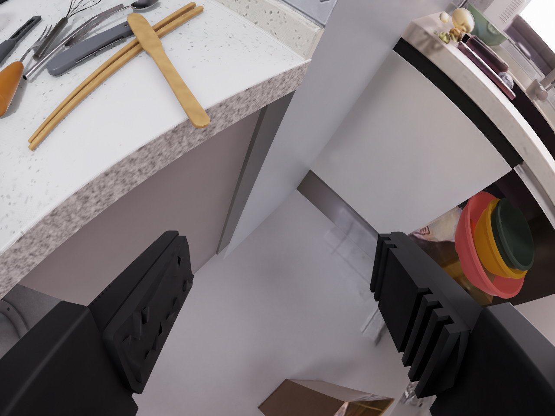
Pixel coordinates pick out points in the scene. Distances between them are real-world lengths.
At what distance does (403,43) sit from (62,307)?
0.732 meters

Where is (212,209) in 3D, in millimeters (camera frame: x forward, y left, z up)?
(558, 131, -3)

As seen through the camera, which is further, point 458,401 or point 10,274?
point 10,274

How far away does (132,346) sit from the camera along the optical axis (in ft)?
0.122

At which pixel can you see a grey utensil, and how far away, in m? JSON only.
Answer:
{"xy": [111, 37], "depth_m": 0.202}

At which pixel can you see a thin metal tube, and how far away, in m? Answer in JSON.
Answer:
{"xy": [39, 63], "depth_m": 0.169}

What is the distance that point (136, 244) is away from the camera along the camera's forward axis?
0.366 meters

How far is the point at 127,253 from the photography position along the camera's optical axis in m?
0.359

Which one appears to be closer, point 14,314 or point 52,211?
point 52,211

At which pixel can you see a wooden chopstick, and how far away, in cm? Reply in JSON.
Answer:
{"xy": [111, 67], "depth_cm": 19.1}

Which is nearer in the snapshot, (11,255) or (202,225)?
(11,255)

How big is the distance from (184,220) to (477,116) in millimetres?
681

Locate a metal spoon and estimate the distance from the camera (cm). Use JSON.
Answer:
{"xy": [137, 4], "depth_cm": 24.4}

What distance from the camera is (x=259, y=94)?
25.6cm

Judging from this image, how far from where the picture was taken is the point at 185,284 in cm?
6.3

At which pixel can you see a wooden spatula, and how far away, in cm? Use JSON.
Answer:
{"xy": [136, 25], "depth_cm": 21.3}

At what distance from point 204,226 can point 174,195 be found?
0.254 m

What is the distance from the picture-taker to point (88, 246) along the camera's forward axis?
25.8 cm

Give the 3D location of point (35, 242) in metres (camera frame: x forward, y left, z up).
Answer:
(0.144, 0.166, -0.024)

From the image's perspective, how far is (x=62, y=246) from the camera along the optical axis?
0.703ft

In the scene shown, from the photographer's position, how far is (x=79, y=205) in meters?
0.165

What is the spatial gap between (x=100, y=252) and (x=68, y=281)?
5.5 centimetres
